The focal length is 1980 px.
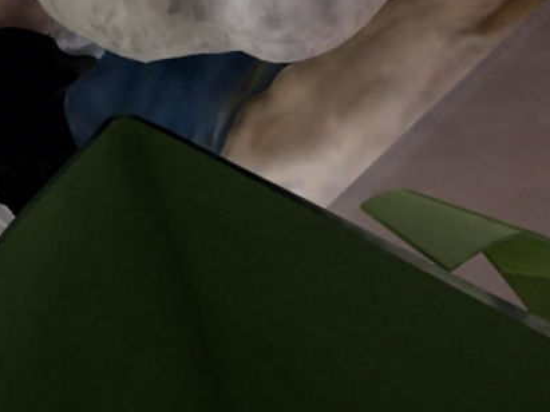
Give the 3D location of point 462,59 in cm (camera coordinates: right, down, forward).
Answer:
(7.9, -6.2, 83.7)

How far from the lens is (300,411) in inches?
19.56

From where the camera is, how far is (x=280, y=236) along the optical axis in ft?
1.358

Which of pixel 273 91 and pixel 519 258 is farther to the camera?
pixel 273 91

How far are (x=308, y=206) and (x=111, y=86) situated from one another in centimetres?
47.7

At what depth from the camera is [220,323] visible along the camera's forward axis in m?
0.481

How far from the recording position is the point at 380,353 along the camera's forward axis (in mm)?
433

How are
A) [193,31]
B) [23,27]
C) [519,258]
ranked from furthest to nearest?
[23,27]
[193,31]
[519,258]

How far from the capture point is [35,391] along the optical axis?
0.438 m

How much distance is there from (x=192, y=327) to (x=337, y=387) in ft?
0.152

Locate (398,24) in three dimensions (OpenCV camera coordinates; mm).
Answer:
(52, -77, 839)

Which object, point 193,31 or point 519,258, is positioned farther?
point 193,31

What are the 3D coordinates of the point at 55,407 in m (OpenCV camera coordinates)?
(-0.050, 0.046, 0.453)

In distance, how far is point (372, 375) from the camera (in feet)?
1.462

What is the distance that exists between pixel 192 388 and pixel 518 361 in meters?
0.141

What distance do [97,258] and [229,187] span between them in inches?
1.59

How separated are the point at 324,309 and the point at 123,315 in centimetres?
5.3

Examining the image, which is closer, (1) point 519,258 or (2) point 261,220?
(2) point 261,220

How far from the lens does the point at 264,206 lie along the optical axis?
0.406 meters

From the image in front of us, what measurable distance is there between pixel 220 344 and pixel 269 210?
0.095 meters

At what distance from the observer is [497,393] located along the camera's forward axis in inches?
16.25

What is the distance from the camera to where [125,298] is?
45.5 cm

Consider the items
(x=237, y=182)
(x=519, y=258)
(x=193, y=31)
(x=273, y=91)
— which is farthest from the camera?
(x=273, y=91)
